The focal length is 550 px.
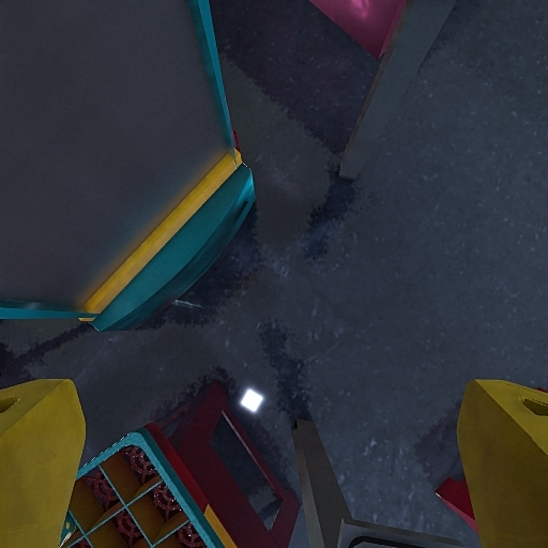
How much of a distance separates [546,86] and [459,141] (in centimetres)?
25.9

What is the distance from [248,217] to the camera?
1322 millimetres

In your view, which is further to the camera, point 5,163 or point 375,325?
point 375,325

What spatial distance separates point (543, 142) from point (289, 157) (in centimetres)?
61.8

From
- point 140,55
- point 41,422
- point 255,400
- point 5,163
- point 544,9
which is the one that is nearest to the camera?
point 41,422

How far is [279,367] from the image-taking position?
50.77 inches

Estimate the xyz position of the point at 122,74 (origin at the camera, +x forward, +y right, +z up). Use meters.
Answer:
(0.543, -0.149, 0.197)

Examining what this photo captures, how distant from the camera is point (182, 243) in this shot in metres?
1.07

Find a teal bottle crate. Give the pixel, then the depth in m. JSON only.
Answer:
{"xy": [178, 478], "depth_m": 0.732}

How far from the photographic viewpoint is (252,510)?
957mm

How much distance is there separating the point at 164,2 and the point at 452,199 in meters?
0.97

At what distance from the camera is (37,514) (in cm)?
8.1

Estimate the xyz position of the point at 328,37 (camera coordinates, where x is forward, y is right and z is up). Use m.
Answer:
(1.364, 0.134, 0.584)

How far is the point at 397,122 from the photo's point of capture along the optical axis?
134.4cm

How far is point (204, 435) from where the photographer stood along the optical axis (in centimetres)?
98.1

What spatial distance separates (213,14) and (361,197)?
0.59m

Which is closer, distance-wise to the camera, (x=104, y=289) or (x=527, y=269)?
(x=104, y=289)

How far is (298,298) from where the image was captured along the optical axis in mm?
1305
